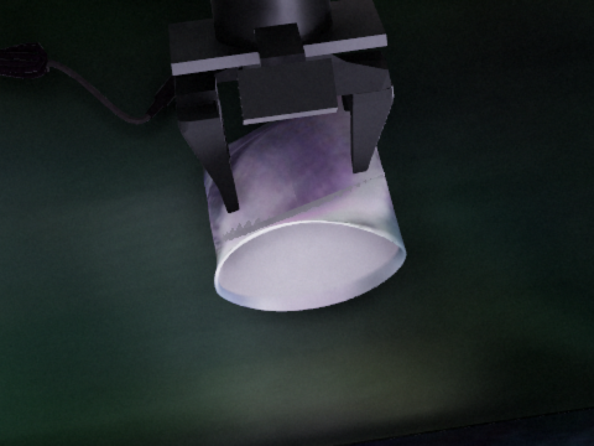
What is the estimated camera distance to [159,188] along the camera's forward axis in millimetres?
1070

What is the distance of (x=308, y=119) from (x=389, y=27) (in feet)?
0.323

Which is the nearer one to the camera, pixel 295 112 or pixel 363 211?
pixel 295 112

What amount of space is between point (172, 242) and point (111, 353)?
2.64 inches

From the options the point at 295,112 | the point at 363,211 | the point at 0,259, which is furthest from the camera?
the point at 0,259

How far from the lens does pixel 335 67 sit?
982mm

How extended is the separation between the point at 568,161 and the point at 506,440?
0.511ft

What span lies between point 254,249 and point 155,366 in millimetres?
78

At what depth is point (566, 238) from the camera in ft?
3.445

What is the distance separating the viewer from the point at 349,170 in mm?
1016

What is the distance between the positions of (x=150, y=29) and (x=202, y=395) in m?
0.212

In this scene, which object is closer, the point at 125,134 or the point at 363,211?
the point at 363,211

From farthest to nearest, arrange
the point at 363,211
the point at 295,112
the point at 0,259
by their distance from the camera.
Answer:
the point at 0,259 > the point at 363,211 > the point at 295,112

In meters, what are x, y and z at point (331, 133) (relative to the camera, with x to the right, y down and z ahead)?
(0.017, -0.044, 1.025)

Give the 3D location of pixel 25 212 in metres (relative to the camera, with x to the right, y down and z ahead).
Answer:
(-0.140, -0.005, 1.067)

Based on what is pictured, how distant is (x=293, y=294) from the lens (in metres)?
1.017

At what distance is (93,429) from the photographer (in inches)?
39.96

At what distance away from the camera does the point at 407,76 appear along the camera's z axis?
3.588 ft

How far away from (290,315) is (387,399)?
66 millimetres

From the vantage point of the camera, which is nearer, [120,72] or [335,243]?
[335,243]

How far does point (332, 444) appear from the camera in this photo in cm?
100.7

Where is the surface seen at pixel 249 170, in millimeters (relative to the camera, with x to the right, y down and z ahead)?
(-24, -26, 1025)

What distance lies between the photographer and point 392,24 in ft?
3.634
